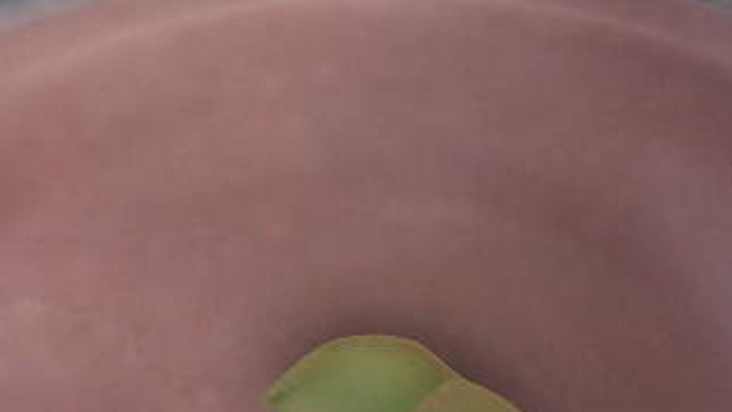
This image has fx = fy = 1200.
Answer this for the image: pixel (119,269) closer to the camera than pixel (17,167)? Yes or no?
no
what depth is pixel (346,327) at
about 6.0 inches
Hey, which is nearer the camera, pixel (529,318) or pixel (411,79)?
pixel (411,79)
How much distance separates the camera from pixel (200,160)?
about 5.3 inches
Estimate the distance between the camera and pixel (587,239).
about 5.6 inches
How far is pixel (411,79) from pixel (587,239)?
about 1.3 inches
